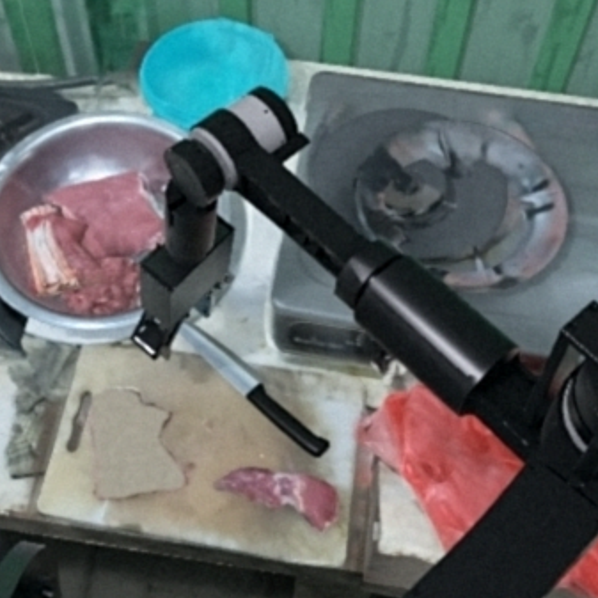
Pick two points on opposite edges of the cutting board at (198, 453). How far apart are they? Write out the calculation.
True span ≈ 34.1 cm
Edges: (57, 436), (354, 473)
Apparent span = sqrt((354 - 57)^2 + (473 - 436)^2) = 299 px
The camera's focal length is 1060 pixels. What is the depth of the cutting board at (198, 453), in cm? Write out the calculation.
Distance = focal length * true span / apparent span = 1060 * 34.1 / 299 = 120.9 cm
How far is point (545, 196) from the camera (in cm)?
123.3
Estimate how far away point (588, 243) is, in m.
1.224
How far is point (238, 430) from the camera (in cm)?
122.0
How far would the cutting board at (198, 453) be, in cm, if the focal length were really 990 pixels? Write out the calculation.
Distance = focal length * true span / apparent span = 990 * 34.1 / 299 = 112.9 cm
